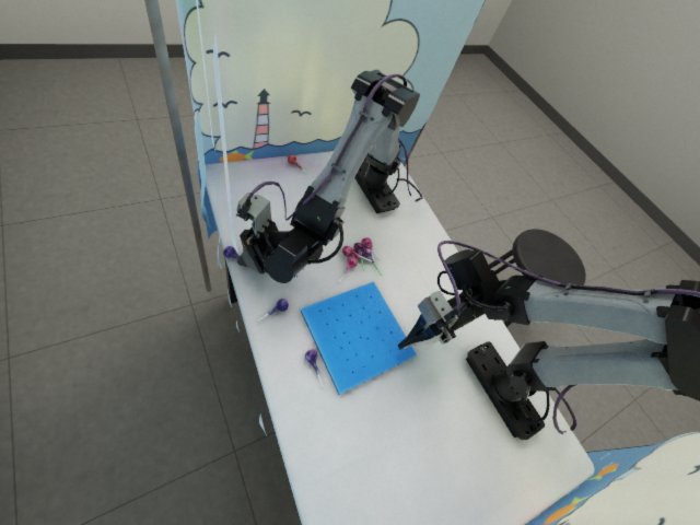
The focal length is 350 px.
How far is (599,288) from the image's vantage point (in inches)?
20.07

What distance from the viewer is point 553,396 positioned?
1646 millimetres

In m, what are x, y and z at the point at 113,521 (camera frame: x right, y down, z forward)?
(-0.718, 0.784, 1.061)

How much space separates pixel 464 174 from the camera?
2.390 metres

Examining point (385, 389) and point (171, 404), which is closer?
point (385, 389)

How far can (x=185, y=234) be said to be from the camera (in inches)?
64.44

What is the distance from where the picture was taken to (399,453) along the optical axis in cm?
66.2

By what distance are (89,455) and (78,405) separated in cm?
17.3

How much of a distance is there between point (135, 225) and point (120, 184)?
0.268m

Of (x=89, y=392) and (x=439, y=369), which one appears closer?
(x=439, y=369)

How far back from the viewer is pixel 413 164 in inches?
91.20

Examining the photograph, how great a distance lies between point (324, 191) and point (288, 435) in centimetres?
44.2

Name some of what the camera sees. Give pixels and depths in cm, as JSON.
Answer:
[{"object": "blue block", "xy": [357, 353], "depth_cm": 73.5}]

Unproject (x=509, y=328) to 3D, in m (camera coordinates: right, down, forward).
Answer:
(0.815, 0.339, 1.792)

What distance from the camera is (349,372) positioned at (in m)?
0.710

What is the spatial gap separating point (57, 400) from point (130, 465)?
34.0cm

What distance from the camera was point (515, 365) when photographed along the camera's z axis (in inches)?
25.85

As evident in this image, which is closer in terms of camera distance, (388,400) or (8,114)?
(388,400)
